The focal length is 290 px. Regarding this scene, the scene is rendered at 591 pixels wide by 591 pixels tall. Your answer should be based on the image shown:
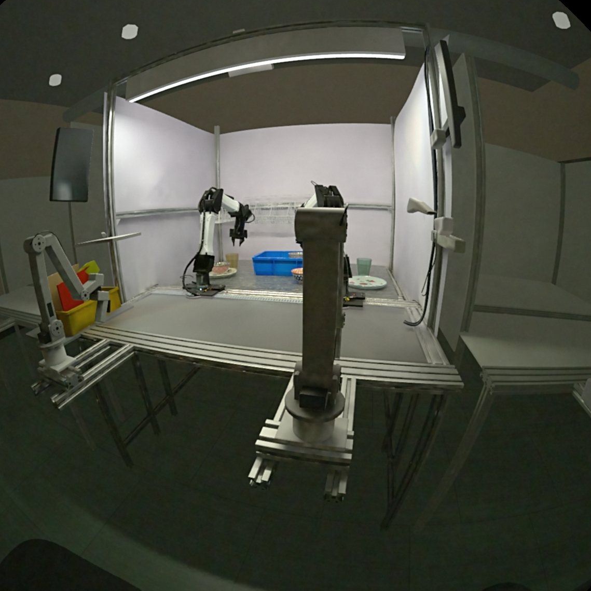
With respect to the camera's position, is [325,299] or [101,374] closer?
[325,299]

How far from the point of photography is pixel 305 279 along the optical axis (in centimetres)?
31.8

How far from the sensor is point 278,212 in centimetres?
184.3

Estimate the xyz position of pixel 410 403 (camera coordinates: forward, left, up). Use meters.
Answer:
(0.945, -0.430, -0.394)

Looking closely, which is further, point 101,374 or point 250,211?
point 250,211

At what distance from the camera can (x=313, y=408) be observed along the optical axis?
34.1 centimetres

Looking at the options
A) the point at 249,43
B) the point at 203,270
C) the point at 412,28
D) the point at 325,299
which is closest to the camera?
the point at 325,299

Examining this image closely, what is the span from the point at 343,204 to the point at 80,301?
3.508 ft

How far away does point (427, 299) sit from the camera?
0.844 meters

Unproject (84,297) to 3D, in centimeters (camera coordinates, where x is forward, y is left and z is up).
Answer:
(57.3, 52.1, 0.2)

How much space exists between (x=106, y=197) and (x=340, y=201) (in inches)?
37.59

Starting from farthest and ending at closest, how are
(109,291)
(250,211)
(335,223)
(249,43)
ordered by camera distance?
(250,211) → (109,291) → (249,43) → (335,223)

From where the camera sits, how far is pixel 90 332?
78.6 cm

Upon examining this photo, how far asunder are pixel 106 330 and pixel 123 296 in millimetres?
314

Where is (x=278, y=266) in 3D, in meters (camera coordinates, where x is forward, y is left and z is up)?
(1.482, 0.089, 0.151)

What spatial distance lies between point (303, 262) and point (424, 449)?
0.669 m

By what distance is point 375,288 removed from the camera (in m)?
1.232

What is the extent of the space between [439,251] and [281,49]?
799mm

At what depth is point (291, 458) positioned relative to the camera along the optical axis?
14.57 inches

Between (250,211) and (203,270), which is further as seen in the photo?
(250,211)

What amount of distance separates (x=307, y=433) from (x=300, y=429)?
0.039ft

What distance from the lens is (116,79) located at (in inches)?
30.65

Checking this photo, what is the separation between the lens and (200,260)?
3.974ft
